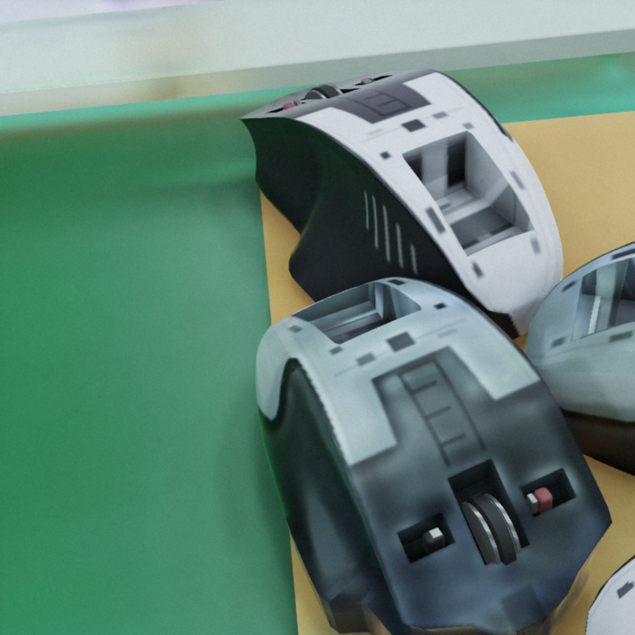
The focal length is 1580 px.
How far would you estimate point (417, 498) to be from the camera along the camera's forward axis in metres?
0.353

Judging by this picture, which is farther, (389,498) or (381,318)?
(381,318)

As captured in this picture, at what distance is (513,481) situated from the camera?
1.169 feet

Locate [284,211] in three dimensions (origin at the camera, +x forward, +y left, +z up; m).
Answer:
(0.477, 0.010, 0.032)

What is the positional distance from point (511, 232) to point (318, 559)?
119mm

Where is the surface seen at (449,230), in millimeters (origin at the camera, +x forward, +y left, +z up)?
(420, -35, 23)

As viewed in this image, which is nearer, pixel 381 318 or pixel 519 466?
pixel 519 466

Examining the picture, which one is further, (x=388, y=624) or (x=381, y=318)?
(x=381, y=318)

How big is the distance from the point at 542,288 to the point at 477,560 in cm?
10.3

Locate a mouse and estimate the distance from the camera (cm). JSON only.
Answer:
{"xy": [360, 428], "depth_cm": 35.9}

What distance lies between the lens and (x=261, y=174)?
0.485m

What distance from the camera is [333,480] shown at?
362mm

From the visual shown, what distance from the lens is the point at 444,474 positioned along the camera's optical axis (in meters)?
0.355

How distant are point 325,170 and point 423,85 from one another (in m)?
0.038

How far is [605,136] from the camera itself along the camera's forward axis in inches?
19.91

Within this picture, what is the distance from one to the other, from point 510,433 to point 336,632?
63 millimetres

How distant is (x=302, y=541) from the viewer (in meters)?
0.370

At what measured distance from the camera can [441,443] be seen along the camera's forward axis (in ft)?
1.173
